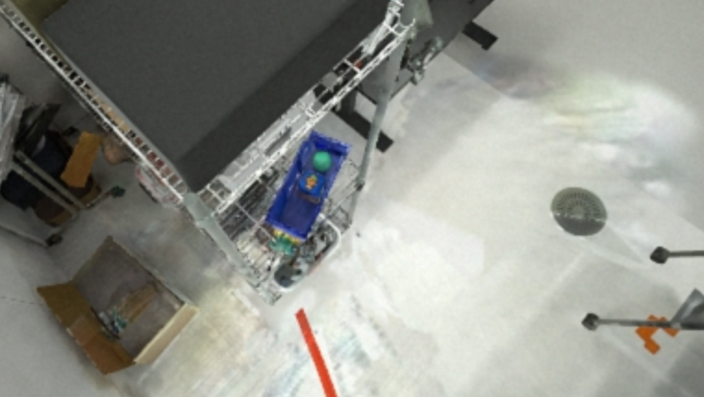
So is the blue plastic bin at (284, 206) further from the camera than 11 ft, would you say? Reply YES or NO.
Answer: NO
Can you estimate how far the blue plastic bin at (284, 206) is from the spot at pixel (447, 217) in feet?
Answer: approximately 3.4 ft
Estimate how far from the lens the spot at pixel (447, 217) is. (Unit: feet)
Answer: approximately 7.9 ft
